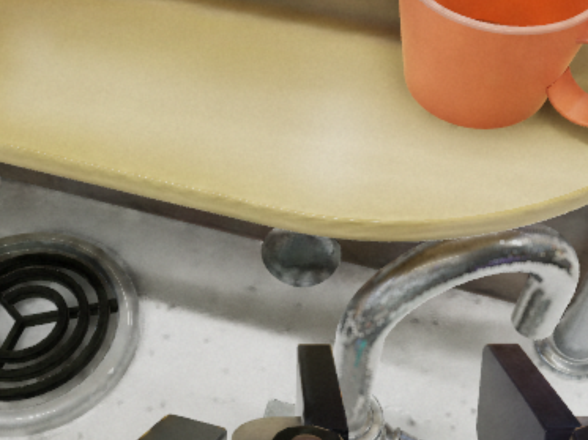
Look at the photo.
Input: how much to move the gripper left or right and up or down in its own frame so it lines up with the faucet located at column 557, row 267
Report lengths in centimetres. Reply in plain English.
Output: To center the faucet located at column 557, row 267 on the tool axis, the gripper moves 8.1 centimetres to the right and 2.2 centimetres down.
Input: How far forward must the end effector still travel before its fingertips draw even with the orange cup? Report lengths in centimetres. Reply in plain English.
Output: The approach depth from the fingertips to the orange cup is about 7.1 centimetres.
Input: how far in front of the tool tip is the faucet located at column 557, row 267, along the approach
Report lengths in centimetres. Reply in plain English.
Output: To be level with the faucet, the gripper must still advance 13.6 centimetres.
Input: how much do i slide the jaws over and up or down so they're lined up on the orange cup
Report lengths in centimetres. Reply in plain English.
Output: Relative to where the gripper currently aims, the orange cup lies 3.1 centimetres to the right and 5.8 centimetres up.
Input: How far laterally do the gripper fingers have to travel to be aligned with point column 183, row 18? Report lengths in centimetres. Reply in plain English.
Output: Laterally, point column 183, row 18 lies away from the gripper tips by 5.3 centimetres to the left.
